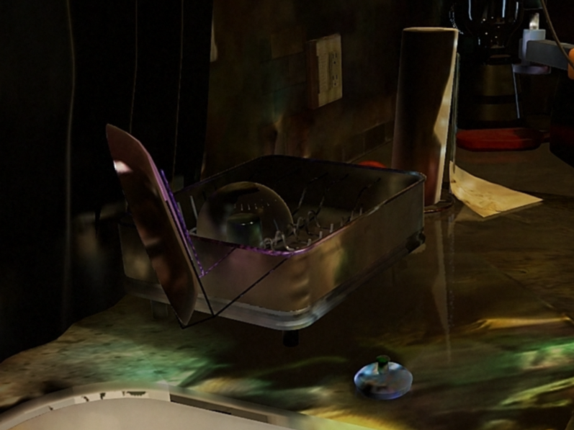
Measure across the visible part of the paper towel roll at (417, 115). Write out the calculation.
Real size: about 8.6 cm
Edge pixels: (395, 113), (449, 118)
Size in the image = sqrt((449 - 395)^2 + (118 - 113)^2) = 54 px
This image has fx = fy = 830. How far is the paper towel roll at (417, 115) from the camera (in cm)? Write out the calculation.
Distance from the camera = focal length * real size / size in the image = 830 * 8.6 / 54 = 132.2 cm
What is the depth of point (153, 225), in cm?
64.8
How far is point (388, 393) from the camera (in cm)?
80.3
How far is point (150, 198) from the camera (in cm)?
65.6
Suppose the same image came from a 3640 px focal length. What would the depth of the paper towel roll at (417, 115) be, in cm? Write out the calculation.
Distance from the camera = focal length * real size / size in the image = 3640 * 8.6 / 54 = 579.7 cm
